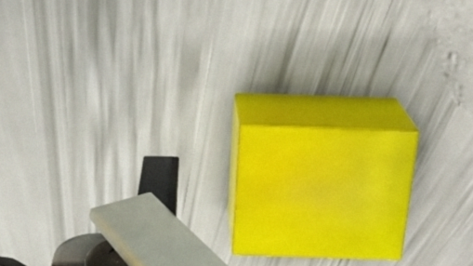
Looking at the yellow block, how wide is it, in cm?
3.7 cm.

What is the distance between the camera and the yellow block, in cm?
17.6 cm.

